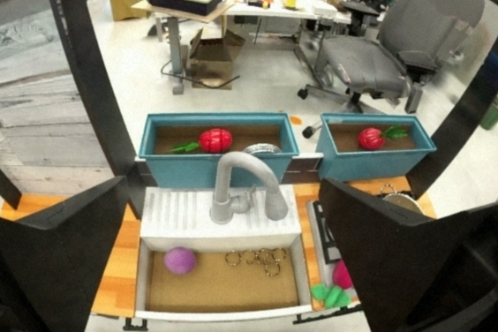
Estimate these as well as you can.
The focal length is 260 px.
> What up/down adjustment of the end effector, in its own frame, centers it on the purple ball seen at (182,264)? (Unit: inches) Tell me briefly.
Move the gripper 13.5 inches down.
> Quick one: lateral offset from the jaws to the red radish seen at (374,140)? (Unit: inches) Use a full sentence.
Lining my fingers up with the red radish seen at (374,140) takes a sideways move of 12.0 inches right.
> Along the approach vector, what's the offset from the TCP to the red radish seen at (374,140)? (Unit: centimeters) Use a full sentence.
The red radish seen at (374,140) lies ahead of the gripper tips, along the gripper axis, by 30.7 centimeters.
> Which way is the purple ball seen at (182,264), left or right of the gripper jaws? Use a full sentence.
With the gripper as reference, the purple ball seen at (182,264) sits to the left.
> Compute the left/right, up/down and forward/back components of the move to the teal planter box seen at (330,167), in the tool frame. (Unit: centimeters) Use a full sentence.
It's 21.6 centimeters right, 14.1 centimeters down and 31.2 centimeters forward in the gripper's frame.
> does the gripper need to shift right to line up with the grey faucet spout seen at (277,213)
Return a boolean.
True
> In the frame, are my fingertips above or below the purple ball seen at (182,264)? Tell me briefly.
The fingertips appear above the purple ball seen at (182,264) in the frame.
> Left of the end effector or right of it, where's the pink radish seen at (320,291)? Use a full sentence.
Measured against the claw, the pink radish seen at (320,291) lies right.
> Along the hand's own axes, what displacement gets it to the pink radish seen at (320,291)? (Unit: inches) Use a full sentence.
Move the gripper 7.4 inches right, 13.1 inches down and 7.1 inches forward.
